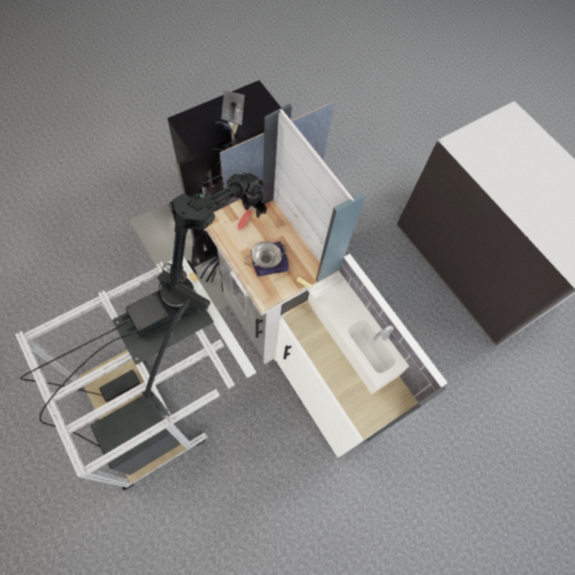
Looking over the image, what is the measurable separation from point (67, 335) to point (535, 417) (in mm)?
1966

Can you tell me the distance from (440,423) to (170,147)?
181.7 cm

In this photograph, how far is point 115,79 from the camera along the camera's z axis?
268.5cm

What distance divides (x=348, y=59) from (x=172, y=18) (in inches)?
41.43

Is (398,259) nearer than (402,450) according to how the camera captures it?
No

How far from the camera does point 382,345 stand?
152.4 centimetres

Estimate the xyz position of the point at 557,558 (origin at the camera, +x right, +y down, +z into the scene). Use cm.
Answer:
(99.6, 99.9, 183.6)

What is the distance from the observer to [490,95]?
2797 mm

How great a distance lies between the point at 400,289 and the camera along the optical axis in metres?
2.258

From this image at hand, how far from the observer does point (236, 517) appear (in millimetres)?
1830

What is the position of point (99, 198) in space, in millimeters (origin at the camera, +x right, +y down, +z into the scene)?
(-895, -425, 2368)

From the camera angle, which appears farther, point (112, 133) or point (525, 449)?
point (112, 133)

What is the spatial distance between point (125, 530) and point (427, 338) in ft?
4.628

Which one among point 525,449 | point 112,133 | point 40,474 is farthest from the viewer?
point 112,133

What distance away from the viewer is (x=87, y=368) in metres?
2.026

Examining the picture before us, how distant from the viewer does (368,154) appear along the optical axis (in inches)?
101.29

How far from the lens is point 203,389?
6.624 ft
